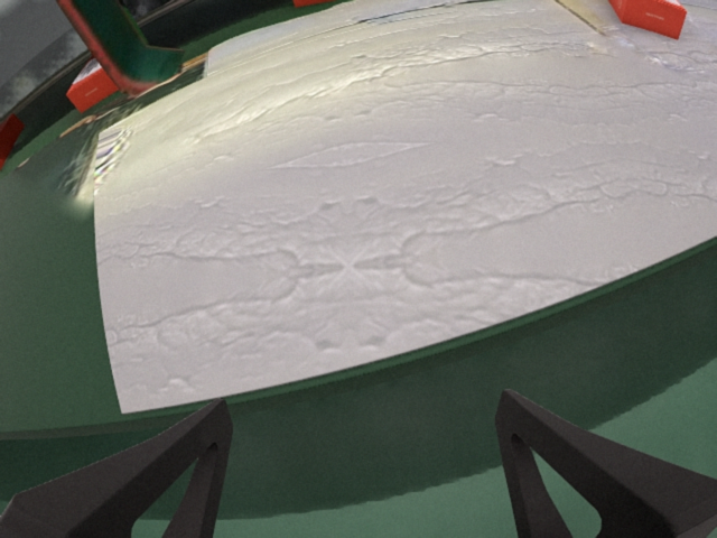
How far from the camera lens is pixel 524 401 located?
0.313ft

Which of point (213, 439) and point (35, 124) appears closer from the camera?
point (213, 439)

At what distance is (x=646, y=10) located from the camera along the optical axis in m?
0.294

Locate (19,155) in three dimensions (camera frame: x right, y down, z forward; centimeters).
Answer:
(-69.9, -23.5, 51.7)

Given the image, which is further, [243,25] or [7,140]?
[7,140]

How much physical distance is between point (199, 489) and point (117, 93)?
0.644m

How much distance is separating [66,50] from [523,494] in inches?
58.74

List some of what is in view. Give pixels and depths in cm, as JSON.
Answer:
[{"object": "red box", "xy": [642, 15], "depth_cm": 30.3}]

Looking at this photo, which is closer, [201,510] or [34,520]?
[34,520]

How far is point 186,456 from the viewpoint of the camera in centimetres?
8.0

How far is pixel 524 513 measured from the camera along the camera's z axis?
8.2 cm

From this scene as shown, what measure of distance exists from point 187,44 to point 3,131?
519 mm

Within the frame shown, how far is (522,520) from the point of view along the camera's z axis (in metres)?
0.083

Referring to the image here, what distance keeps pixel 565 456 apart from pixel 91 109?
2.414 ft

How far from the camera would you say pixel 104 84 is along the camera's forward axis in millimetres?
470

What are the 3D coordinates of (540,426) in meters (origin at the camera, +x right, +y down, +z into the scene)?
(0.046, 0.040, 0.081)

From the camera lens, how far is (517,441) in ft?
0.320

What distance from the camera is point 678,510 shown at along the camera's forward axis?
0.035 meters
